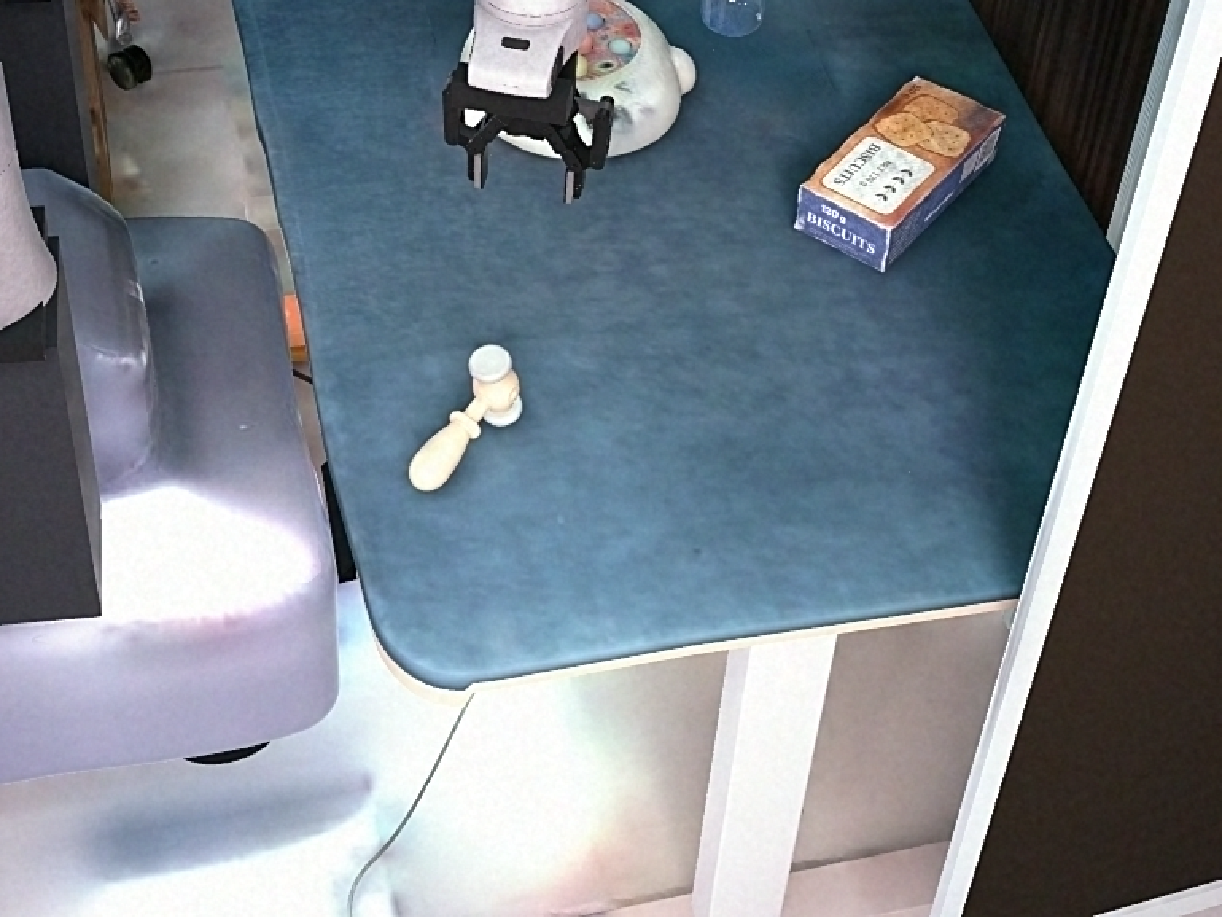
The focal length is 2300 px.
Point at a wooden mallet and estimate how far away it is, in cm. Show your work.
Pixel: (443, 446)
Edge pixels: (437, 488), (510, 359)
Size in pixels = √((510 - 437)² + (488 - 359)²) = 148 px
True size ≈ 11.7 cm
Depth = focal length × true size / size in pixels = 2300 × 11.7 / 148 = 181.8 cm
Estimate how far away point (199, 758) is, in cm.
244.4
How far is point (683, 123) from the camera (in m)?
2.153
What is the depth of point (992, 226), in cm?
207.5
